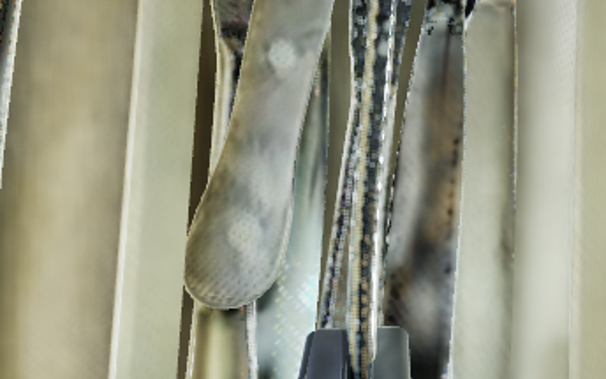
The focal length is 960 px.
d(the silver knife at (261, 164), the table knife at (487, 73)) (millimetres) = 64
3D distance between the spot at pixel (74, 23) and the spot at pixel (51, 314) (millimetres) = 62
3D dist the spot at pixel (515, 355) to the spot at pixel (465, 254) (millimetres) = 26
